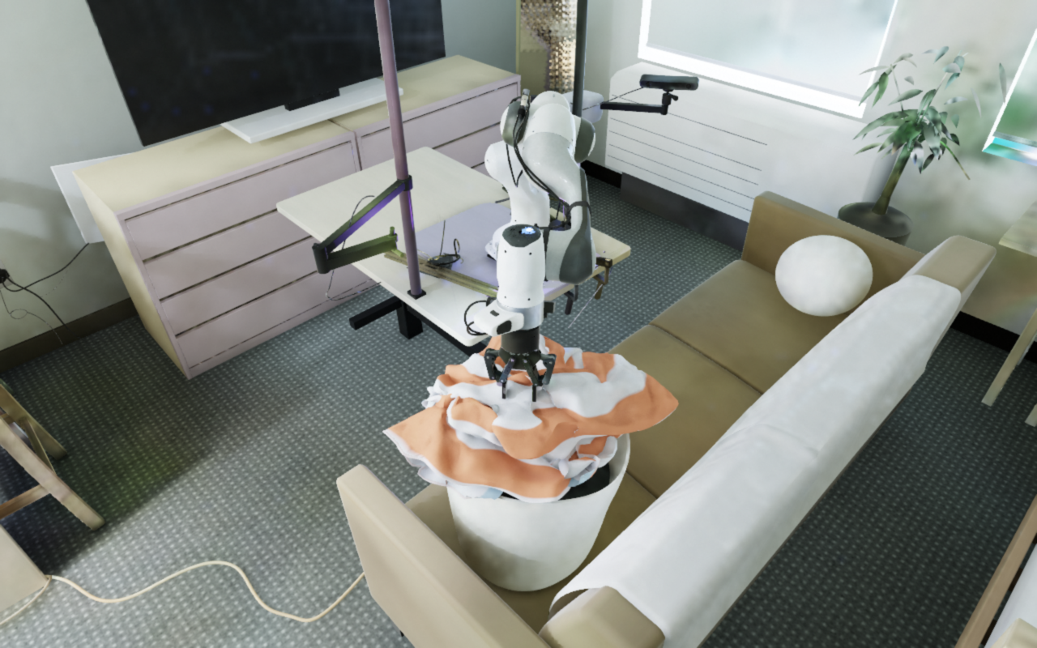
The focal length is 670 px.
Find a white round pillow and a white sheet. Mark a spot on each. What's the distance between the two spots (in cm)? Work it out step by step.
White round pillow: pixel (825, 262), depth ≈ 216.0 cm
White sheet: pixel (746, 502), depth ≈ 127.0 cm
Difference in the image plane ≈ 77.3 cm
Depth difference = 216.0 - 127.0 = 89.0 cm
Total distance = sqrt(difference in the image plane^2 + depth difference^2) = sqrt(77.3^2 + 89.0^2) = 117.9 cm
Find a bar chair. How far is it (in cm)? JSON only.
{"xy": [10, 445], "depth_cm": 190.8}
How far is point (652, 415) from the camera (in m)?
1.480
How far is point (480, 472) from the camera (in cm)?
130.9
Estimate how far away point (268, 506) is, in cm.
228.5
